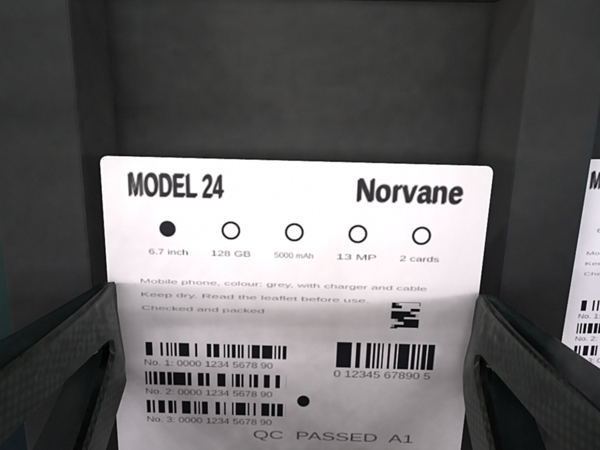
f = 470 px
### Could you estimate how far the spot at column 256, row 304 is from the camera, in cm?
9.9

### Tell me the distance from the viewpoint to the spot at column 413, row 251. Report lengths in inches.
3.8

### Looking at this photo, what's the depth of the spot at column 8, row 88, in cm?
10.2

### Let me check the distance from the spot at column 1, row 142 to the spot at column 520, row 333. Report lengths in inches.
4.5

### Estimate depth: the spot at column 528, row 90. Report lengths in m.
0.101

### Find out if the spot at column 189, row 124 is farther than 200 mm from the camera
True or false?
false

